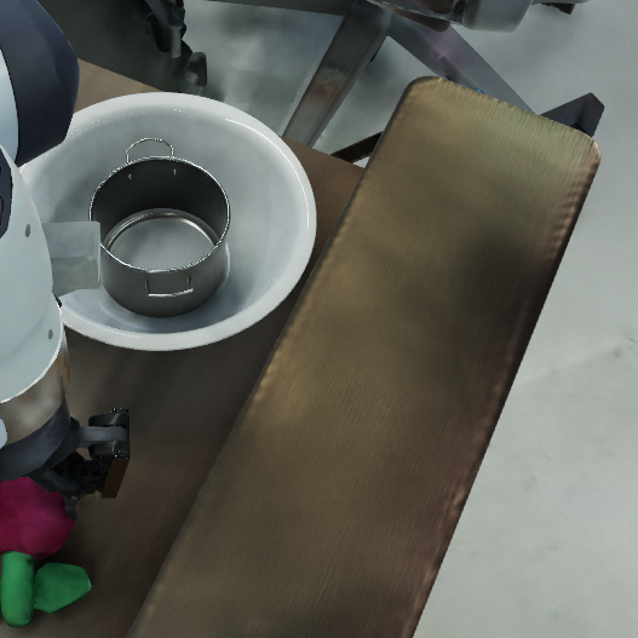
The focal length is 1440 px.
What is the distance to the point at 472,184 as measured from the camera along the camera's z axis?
3.050 ft

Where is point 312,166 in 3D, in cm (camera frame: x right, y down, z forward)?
(-0.5, -11.6, 108.8)

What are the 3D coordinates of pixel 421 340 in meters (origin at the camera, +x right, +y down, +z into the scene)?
(0.062, 0.013, 0.869)

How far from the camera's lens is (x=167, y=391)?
983 mm

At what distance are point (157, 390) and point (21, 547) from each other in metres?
0.15

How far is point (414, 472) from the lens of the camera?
2.707 feet

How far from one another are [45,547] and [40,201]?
0.24 m

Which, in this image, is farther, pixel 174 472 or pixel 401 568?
pixel 174 472

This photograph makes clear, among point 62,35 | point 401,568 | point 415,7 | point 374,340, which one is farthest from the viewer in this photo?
point 415,7

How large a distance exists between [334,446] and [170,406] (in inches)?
7.29

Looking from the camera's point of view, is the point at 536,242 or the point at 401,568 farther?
the point at 536,242

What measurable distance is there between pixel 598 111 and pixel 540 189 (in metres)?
0.09

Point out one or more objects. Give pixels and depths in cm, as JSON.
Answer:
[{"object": "pink plush radish", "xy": [28, 521], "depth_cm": 88.9}, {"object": "silver metal pot", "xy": [161, 188], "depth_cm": 102.4}]

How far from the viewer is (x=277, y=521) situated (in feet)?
2.64

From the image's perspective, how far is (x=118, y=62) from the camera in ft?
6.12

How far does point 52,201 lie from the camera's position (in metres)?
1.00

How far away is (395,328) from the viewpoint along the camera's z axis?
871mm

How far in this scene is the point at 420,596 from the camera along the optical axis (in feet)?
2.59
